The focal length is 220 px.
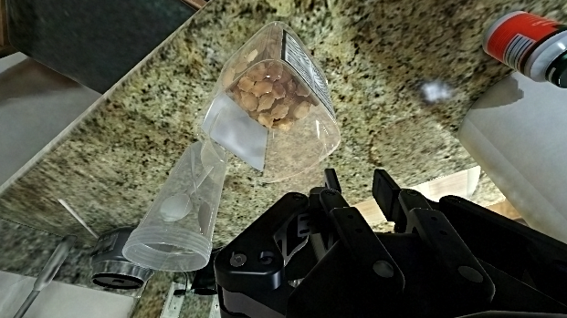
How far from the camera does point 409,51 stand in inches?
10.67

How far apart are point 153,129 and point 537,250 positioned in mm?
448

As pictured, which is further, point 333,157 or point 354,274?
point 333,157

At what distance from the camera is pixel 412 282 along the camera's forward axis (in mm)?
68

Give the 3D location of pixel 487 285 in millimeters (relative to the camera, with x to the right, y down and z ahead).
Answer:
(57, 35, 58)

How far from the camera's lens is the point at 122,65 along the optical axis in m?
0.635

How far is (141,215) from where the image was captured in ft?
1.977

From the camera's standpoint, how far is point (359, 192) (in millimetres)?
507

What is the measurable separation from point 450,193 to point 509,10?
579mm

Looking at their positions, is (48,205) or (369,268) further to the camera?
(48,205)

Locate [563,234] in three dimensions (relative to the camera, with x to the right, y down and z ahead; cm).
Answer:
(29.9, 8.0, 21.5)

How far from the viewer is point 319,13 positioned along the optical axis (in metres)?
0.246

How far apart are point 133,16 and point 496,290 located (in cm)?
76.0

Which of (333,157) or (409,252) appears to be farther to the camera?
(333,157)

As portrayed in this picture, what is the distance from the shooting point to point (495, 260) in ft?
0.303

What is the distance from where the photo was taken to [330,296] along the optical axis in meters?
0.066

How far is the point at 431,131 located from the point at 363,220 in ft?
1.212
